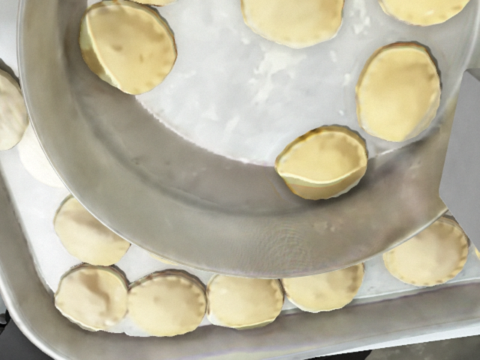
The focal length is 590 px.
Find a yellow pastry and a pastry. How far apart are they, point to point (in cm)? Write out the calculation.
Yellow pastry: at (127, 49), depth ≈ 31.7 cm
Pastry: at (154, 316), depth ≈ 42.0 cm
Difference in the image plane ≈ 16.6 cm
Depth difference = 42.0 - 31.7 = 10.3 cm
Total distance = √(difference in the image plane² + depth difference²) = √(16.6² + 10.3²) = 19.5 cm
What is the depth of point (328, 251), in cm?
34.5
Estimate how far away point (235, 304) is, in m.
0.417
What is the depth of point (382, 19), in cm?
32.1
